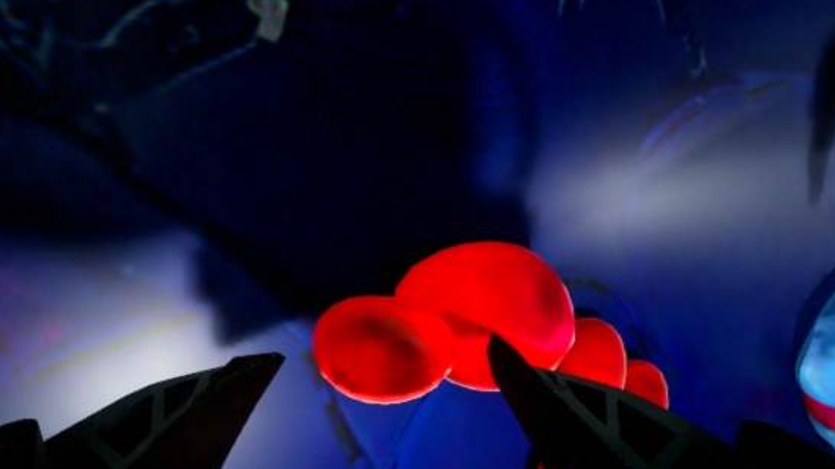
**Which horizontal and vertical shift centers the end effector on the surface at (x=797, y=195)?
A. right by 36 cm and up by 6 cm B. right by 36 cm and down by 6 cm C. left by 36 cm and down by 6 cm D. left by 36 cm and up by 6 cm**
A

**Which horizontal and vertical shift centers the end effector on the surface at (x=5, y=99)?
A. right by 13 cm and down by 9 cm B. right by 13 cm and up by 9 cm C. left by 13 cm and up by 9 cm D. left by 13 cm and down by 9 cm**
C

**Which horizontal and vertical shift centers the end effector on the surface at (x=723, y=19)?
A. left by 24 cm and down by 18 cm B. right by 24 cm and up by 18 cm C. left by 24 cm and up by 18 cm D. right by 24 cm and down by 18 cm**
B

